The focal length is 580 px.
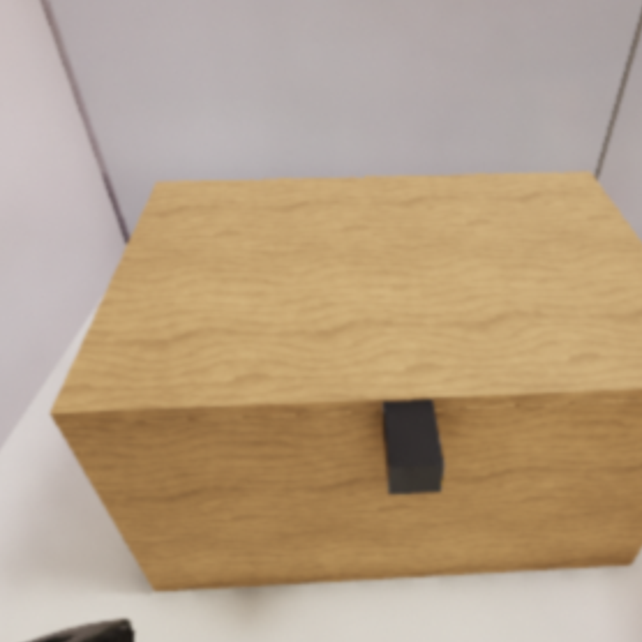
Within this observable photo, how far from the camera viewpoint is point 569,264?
0.263 m

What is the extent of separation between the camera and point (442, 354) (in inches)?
8.62

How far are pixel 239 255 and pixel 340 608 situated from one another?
7.10 inches

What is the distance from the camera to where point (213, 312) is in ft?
0.818

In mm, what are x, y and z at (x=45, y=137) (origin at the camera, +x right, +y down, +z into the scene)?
(-182, -116, 439)

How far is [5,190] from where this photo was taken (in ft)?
1.301

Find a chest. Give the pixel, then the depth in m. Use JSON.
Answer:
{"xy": [539, 336], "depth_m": 0.224}

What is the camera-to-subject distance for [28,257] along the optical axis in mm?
415

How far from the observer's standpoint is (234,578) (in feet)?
0.918

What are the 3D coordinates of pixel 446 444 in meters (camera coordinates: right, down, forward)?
(0.051, 0.051, 0.216)

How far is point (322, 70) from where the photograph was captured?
44.8 cm

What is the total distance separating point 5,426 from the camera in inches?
15.07
